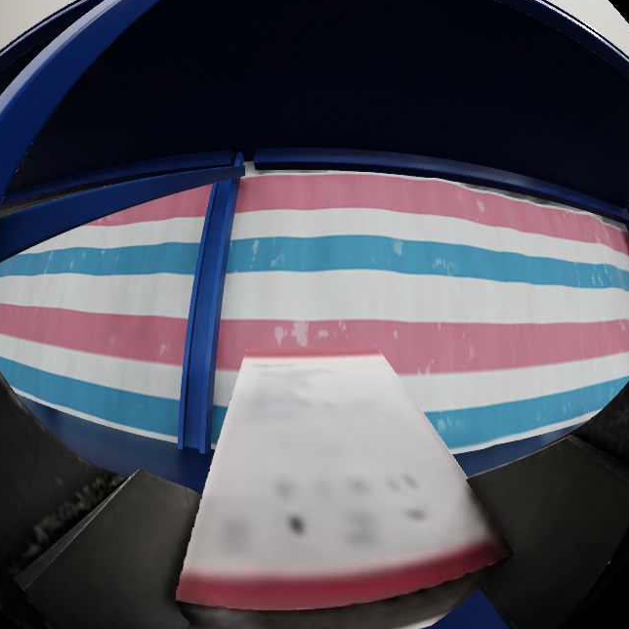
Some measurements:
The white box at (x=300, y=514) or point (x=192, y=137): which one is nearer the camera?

The white box at (x=300, y=514).

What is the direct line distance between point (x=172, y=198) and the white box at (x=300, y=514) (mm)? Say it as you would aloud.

Six hundred twenty-eight millimetres.

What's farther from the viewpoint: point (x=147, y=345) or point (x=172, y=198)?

Point (x=172, y=198).

